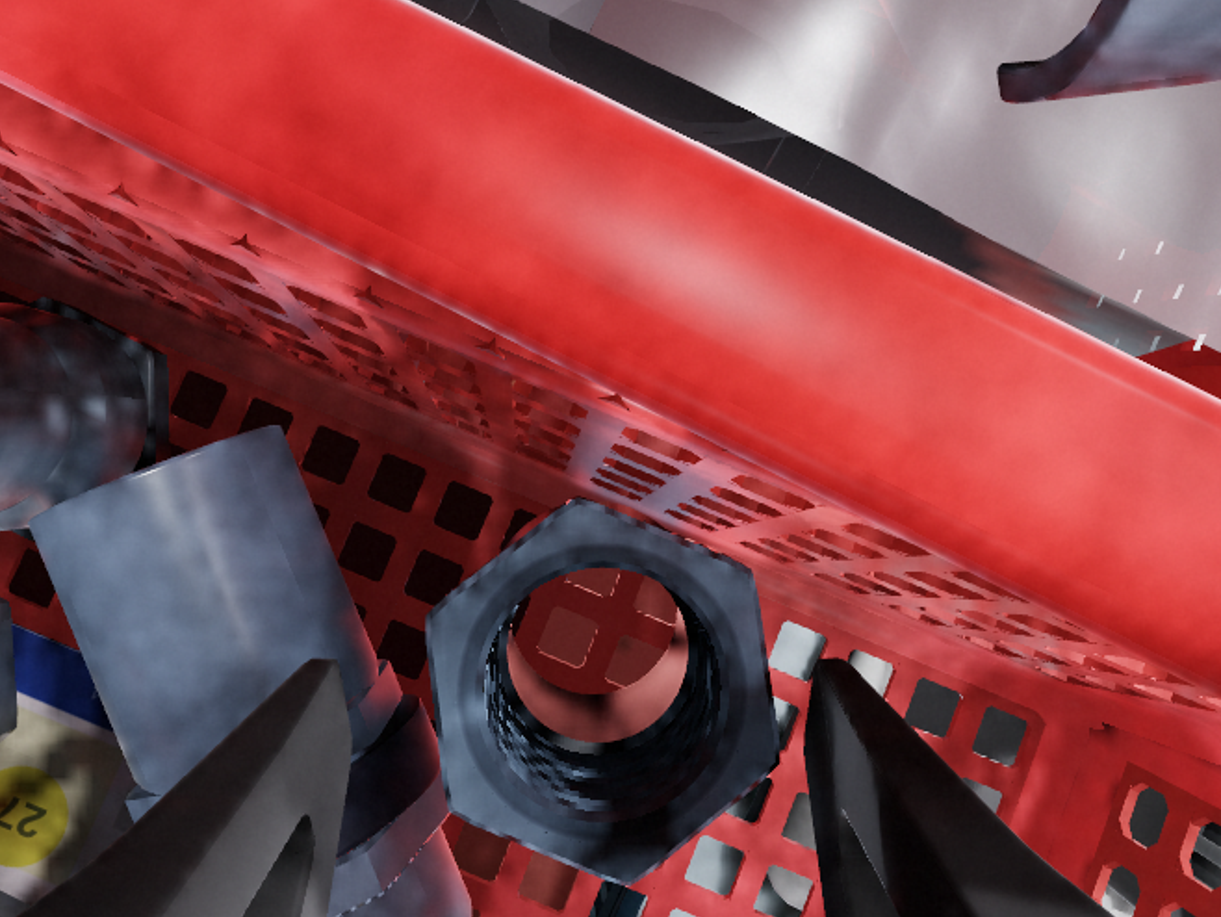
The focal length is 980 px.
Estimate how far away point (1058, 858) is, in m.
0.15
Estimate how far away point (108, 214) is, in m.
0.10
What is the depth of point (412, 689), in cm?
15.5
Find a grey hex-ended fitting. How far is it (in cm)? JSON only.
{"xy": [700, 726], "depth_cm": 10.8}
